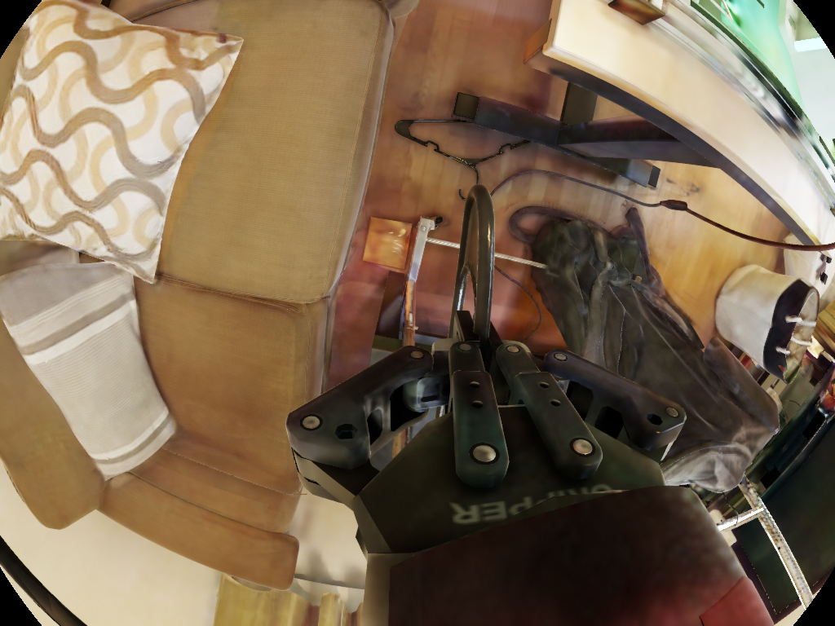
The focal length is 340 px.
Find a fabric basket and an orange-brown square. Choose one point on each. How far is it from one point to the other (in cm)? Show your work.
Fabric basket: pixel (755, 293), depth ≈ 85.7 cm
Orange-brown square: pixel (390, 235), depth ≈ 94.1 cm
Offset in the image plane ≈ 142.8 cm
Depth offset = 94.1 - 85.7 = 8.4 cm
Straight-line distance = sqrt(offset in the image plane^2 + depth offset^2) = sqrt(142.8^2 + 8.4^2) = 143.0 cm
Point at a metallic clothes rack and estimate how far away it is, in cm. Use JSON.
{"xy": [753, 495], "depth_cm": 34.7}
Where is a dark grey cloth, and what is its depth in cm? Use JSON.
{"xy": [730, 395], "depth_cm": 49.7}
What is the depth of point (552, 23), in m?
0.181
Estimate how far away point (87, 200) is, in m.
0.302
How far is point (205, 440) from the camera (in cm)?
75.5
